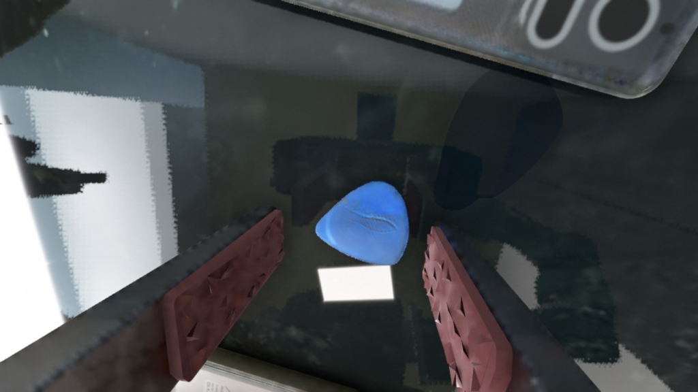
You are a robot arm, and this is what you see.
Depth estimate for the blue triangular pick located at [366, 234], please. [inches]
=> Close to 3.2 inches.
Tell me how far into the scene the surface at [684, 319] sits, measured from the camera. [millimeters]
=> Somewhere near 78 millimeters.
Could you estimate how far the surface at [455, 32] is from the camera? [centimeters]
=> 6.4 centimeters from the camera.
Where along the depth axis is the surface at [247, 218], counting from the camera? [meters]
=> Somewhere near 0.062 meters.
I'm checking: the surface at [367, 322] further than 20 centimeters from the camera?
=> No.
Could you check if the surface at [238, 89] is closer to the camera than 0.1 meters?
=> Yes.
